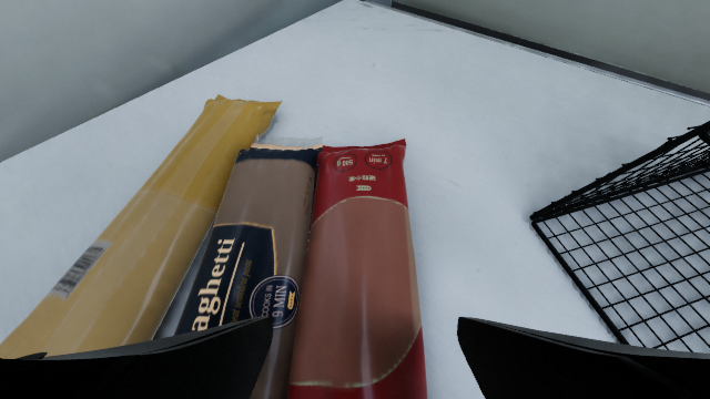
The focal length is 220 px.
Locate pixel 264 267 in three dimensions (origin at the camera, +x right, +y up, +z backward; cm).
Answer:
(-6.1, -4.6, -15.1)

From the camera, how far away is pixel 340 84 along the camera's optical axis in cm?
30.3

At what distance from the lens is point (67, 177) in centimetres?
23.9

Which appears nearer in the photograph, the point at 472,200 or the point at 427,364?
the point at 427,364

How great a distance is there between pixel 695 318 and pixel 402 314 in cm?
19.8

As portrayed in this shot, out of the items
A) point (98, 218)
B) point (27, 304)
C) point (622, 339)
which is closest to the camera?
point (622, 339)

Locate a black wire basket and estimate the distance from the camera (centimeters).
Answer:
(627, 187), 19.6 centimeters

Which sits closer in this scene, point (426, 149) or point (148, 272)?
point (148, 272)

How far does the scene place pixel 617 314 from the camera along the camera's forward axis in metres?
0.148

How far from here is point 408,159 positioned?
231 millimetres

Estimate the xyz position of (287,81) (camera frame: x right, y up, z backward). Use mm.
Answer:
(-94, 166, -313)

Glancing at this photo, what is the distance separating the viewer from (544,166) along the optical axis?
0.713 ft

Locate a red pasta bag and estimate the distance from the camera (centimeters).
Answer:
(362, 225), 15.8 centimeters

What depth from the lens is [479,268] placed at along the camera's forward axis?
17.1 cm

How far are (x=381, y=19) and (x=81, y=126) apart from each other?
1.543 feet

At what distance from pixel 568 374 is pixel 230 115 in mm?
278

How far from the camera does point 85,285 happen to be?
14.4 centimetres

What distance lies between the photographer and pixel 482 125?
250mm

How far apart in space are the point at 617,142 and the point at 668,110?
0.093 metres
